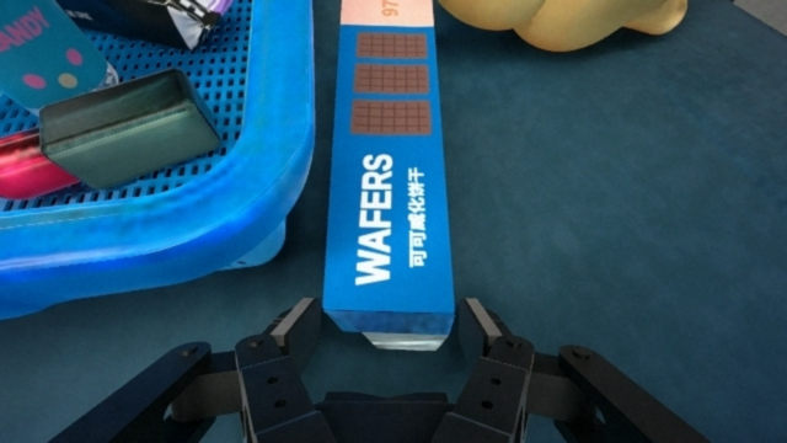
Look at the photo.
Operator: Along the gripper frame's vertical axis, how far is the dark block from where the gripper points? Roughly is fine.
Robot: up by 8 cm
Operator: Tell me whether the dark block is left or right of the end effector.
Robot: left
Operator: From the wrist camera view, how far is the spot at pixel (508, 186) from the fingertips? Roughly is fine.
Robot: 10 cm
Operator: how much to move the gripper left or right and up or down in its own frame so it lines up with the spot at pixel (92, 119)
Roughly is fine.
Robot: left by 14 cm, up by 9 cm
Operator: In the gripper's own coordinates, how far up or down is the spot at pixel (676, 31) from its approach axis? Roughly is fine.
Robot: up by 18 cm
